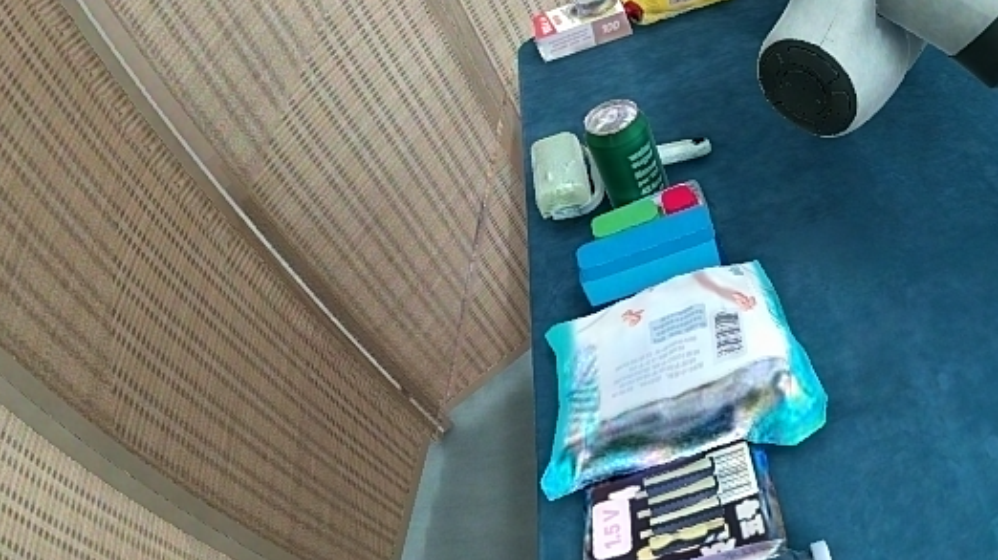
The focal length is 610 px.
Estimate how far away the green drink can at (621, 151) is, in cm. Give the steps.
Physical size ≈ 6.1 cm
Edges: (594, 162), (653, 139)
Size in pixels = √((653 − 594)² + (162 − 139)²) = 63 px
Distance from the camera = focal length × physical size ÷ size in pixels = 610 × 6.1 ÷ 63 = 59.1 cm
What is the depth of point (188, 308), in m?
0.85
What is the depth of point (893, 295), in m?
0.42
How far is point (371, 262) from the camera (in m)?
1.16
